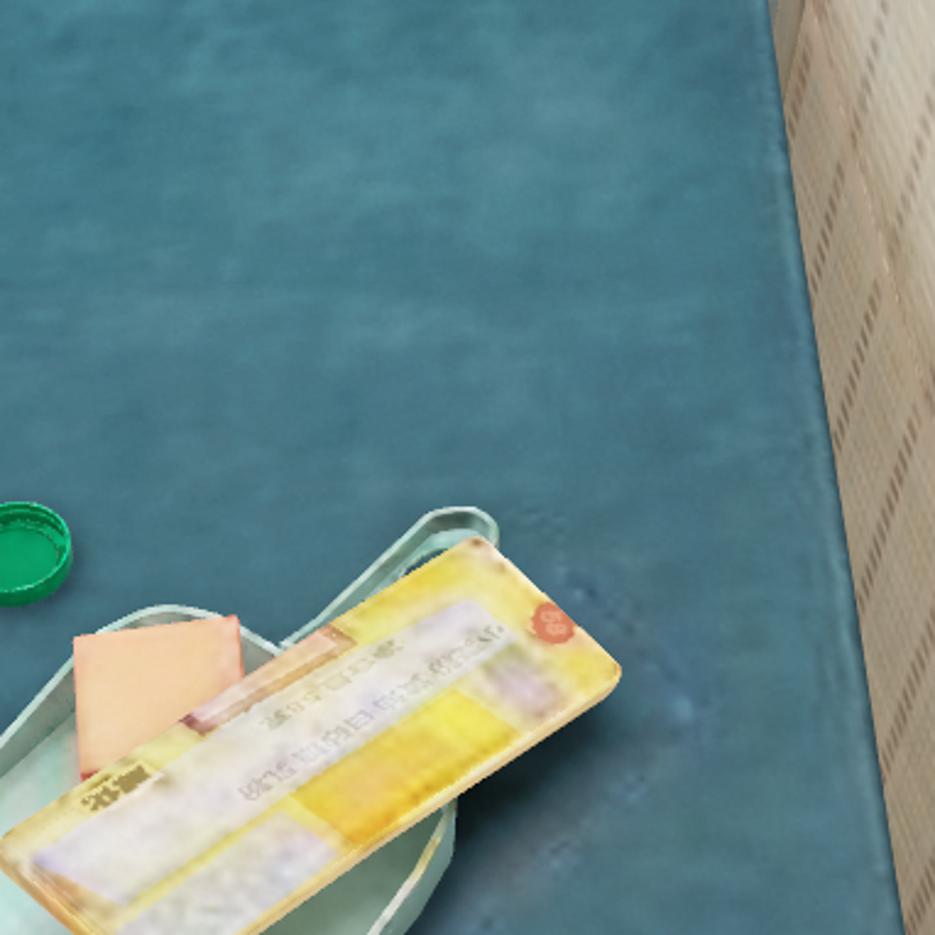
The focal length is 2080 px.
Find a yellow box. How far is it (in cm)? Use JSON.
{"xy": [480, 647], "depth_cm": 62.4}
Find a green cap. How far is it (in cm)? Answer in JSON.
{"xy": [20, 549], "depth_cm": 70.8}
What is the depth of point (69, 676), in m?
0.650
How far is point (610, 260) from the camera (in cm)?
79.8
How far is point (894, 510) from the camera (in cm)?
92.6
